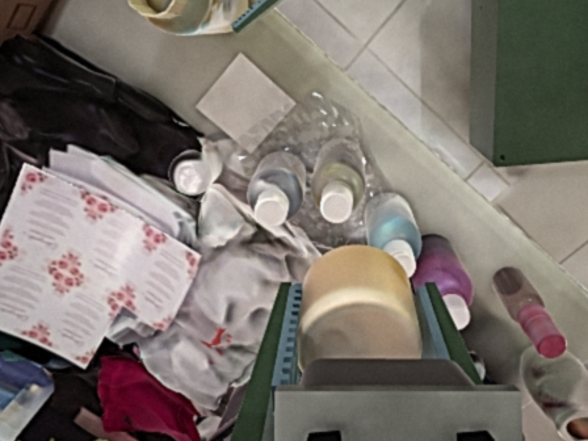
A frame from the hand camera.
<question>Guess how far the floral printed sheets at (133, 248) is from the lens.</question>
<answer>50.6 cm</answer>
<question>Depth-wise, the point at (352, 318) or the red cloth at (142, 387): which comes first?</question>
<answer>the point at (352, 318)</answer>
<question>Pick the farther one: the point at (146, 394) or the point at (376, 292).</question>
<answer>the point at (146, 394)</answer>
<question>Estimate the camera's range to the point at (400, 364).</question>
<answer>6.4 cm</answer>
<question>Check whether the distance from the camera to the point at (502, 435) exceeds 7 cm.</question>
<answer>no</answer>
<question>Compared with the point at (568, 126), is the point at (458, 274) closer to the camera?</question>
<answer>yes</answer>
